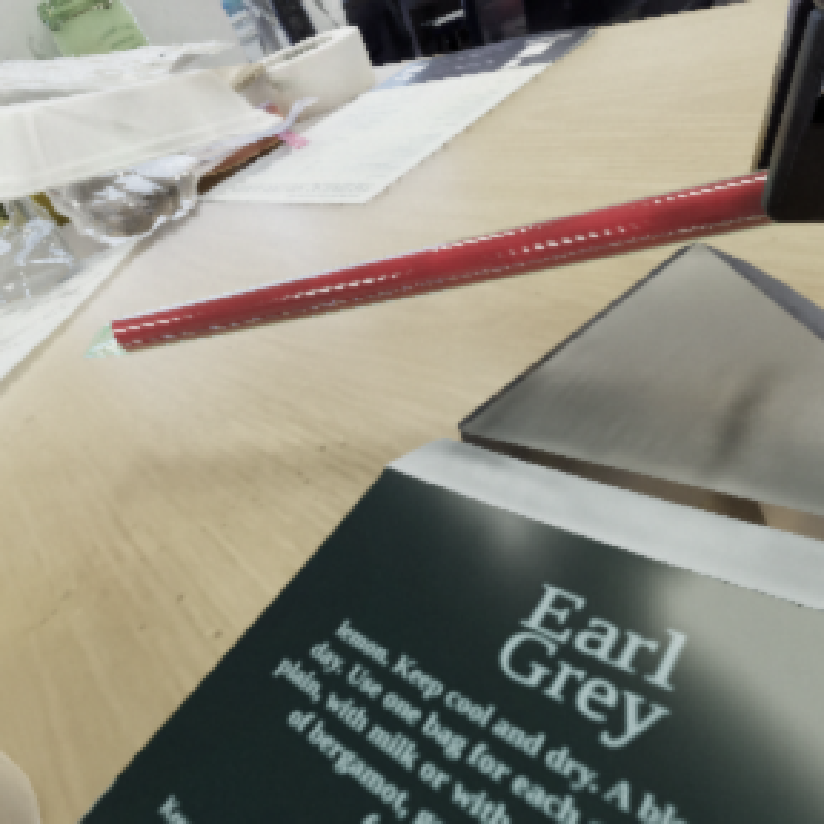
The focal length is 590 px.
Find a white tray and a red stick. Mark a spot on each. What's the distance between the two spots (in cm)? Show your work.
White tray: pixel (47, 158), depth ≈ 42.8 cm
Red stick: pixel (576, 238), depth ≈ 13.7 cm
Difference in the image plane ≈ 34.4 cm
Depth difference = 42.8 − 13.7 = 29.1 cm
Total distance = √(difference in the image plane² + depth difference²) = √(34.4² + 29.1²) = 45.1 cm
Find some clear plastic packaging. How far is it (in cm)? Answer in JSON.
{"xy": [4, 264], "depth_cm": 43.1}
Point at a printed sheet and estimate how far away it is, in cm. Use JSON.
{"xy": [464, 87], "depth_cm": 46.9}
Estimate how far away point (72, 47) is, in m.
0.642
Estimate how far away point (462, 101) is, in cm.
44.0
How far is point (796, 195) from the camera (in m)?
0.117
